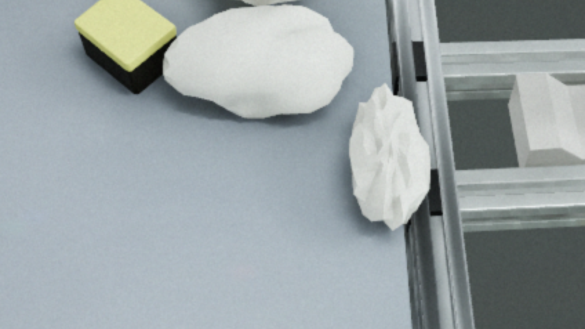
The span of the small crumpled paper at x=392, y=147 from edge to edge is 46 millimetres.
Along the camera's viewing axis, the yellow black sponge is 585 millimetres out.
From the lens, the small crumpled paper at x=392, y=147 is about 539 millimetres away.
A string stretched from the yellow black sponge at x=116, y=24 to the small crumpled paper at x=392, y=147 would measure 196 millimetres.
